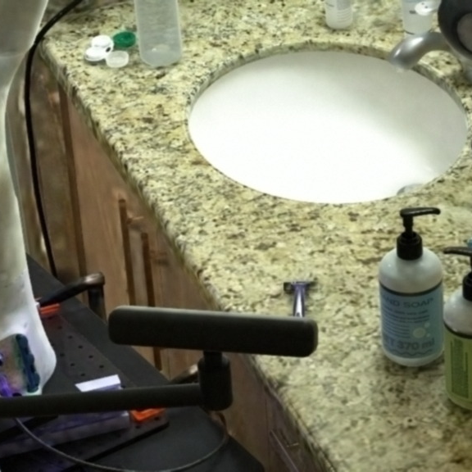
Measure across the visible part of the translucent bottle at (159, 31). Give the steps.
Real size ~ 5.7 cm
Edge pixels: (137, 34), (180, 29)
Apparent size = sqrt((180 - 137)**2 + (34 - 29)**2) = 43 px
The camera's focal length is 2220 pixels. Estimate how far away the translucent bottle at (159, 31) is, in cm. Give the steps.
Depth = focal length * real size / apparent size = 2220 * 5.7 / 43 = 294.3 cm
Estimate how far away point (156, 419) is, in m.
2.529
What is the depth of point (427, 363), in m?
2.391
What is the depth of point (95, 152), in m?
3.104
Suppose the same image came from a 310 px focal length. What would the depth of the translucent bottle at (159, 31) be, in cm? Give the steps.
Depth = focal length * real size / apparent size = 310 * 5.7 / 43 = 41.1 cm
